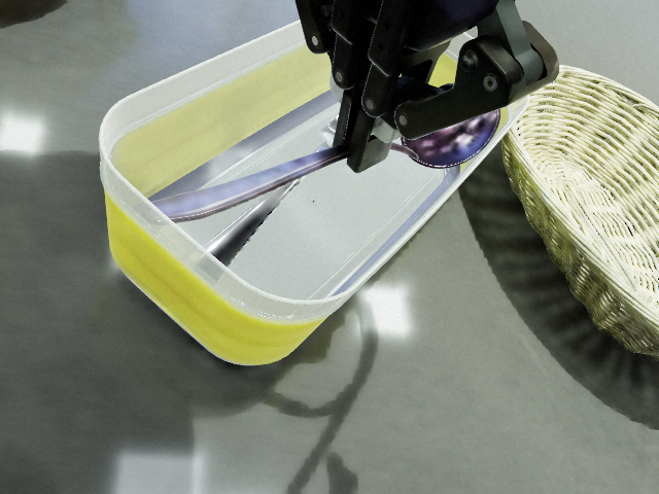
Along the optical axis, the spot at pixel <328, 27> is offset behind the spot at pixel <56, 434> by 3.9 cm.
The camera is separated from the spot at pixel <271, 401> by 24.7 cm.
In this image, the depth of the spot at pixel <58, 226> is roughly 26.3 cm.
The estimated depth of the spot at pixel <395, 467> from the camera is 24.8 cm.
